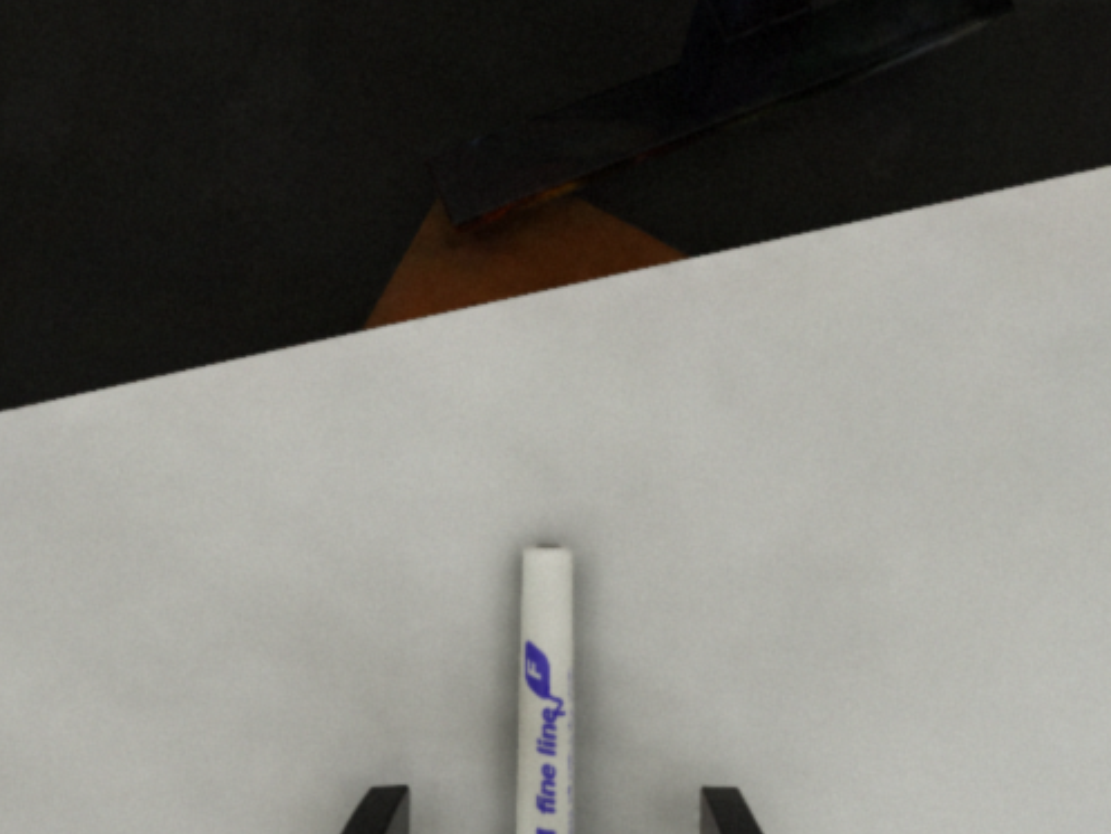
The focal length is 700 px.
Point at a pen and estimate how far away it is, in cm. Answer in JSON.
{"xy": [553, 665], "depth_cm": 13.1}
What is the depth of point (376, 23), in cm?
80.7
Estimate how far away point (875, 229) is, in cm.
15.0
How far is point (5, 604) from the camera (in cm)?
14.1
